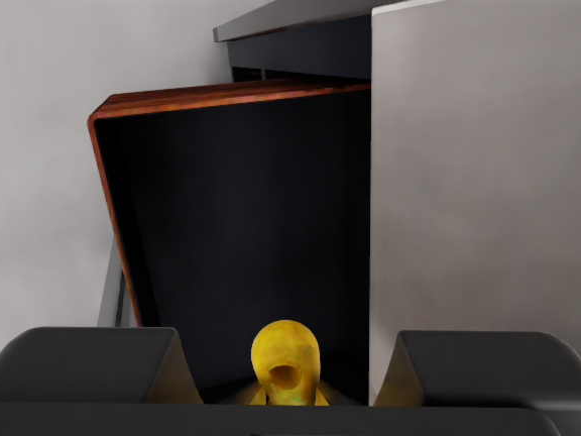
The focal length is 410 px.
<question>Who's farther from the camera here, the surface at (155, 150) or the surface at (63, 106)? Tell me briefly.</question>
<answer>My answer is the surface at (63, 106).</answer>
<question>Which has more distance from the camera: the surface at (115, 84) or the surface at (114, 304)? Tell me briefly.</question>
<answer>That would be the surface at (115, 84).</answer>
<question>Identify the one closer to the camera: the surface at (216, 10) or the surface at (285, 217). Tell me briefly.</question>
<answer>The surface at (285, 217) is in front.</answer>
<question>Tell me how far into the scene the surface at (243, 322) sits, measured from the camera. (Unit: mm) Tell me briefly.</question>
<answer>That's 406 mm.</answer>
